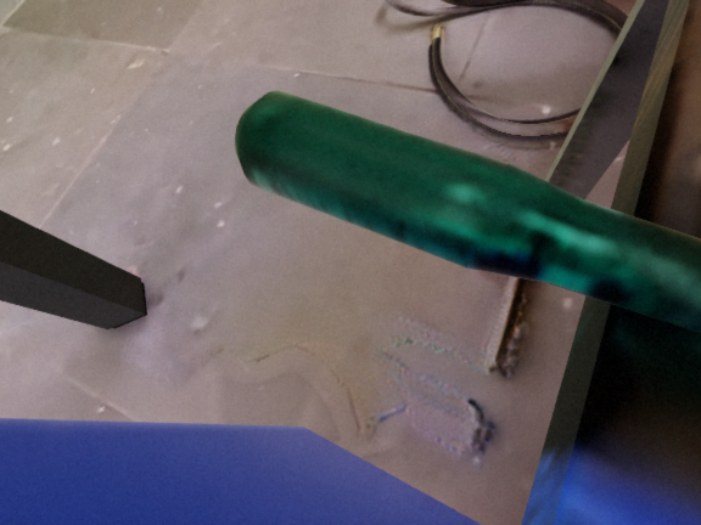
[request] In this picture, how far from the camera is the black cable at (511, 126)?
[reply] 18.6 inches.
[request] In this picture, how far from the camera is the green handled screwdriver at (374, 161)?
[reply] 3.2 inches.
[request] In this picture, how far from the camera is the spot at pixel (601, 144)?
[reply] 9.4 inches.
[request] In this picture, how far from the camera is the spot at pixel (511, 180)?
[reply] 3.0 inches.
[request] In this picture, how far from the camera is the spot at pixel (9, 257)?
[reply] 13.5 inches.
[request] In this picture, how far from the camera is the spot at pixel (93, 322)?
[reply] 18.8 inches.
